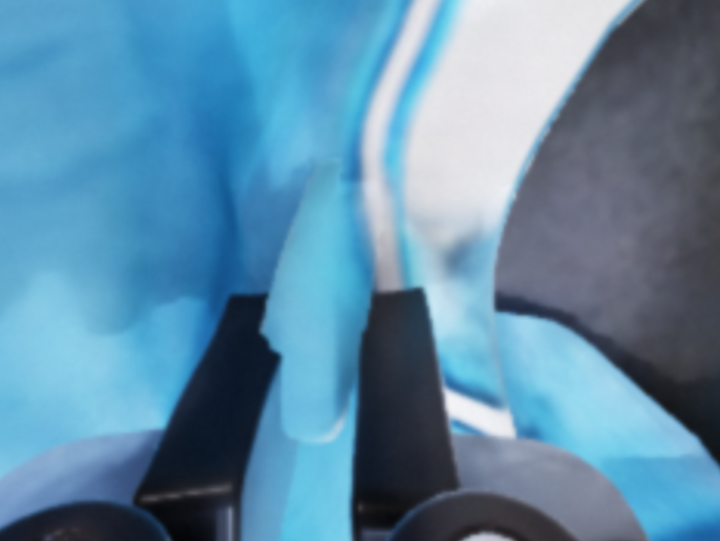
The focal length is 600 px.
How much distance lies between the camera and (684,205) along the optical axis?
0.110 meters

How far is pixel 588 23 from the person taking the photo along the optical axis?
58 mm

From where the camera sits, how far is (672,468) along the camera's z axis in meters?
0.123

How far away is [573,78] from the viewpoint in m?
0.063

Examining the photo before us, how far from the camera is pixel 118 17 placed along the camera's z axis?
2.34 inches

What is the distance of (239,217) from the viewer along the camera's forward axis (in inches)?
2.64

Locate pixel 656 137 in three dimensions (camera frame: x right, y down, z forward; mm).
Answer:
(52, -25, 103)

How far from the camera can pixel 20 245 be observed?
6.2cm

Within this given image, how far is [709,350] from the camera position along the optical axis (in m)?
0.126

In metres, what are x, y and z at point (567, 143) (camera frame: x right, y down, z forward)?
(0.036, -0.023, 0.102)

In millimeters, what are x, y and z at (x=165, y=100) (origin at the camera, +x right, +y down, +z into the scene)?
(-21, -19, 63)

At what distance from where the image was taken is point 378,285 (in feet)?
0.228

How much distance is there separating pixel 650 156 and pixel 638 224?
0.013m

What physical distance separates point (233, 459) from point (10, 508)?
1.6 centimetres
